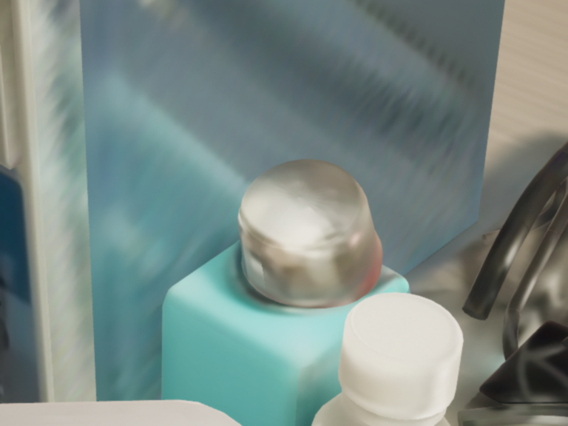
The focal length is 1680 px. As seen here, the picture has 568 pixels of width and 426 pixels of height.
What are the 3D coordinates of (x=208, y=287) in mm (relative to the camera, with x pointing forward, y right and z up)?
(454, -21, -20)

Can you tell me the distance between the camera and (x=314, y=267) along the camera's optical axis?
17.17 inches

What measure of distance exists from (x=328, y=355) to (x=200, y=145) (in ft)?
0.221

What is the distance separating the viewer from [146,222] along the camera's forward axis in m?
0.449

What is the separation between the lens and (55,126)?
401mm

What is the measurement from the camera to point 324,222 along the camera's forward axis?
43.6cm

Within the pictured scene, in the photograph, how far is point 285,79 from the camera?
1.550 feet

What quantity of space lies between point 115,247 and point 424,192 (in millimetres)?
155

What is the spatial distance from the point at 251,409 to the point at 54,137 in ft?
0.310

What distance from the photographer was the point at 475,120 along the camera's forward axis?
1.881 ft

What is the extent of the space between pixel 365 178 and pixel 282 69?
7.3 cm

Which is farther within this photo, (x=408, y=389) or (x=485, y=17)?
(x=485, y=17)

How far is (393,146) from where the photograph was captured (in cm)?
53.7

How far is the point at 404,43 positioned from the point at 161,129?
0.109 meters

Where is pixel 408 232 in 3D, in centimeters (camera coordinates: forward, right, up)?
(56.9, 4.2, -0.7)

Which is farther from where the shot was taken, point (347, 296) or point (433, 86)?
point (433, 86)

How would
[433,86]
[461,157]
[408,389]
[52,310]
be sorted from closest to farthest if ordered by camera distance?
[408,389]
[52,310]
[433,86]
[461,157]

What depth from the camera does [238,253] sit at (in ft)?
1.530

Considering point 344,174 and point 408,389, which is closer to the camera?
point 408,389

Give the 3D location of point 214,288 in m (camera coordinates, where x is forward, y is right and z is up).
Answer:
(0.453, -0.019, -0.020)

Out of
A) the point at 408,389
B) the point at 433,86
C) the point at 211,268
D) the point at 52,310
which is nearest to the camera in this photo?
the point at 408,389

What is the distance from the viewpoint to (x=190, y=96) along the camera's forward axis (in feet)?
1.447

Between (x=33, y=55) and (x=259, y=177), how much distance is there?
88 millimetres
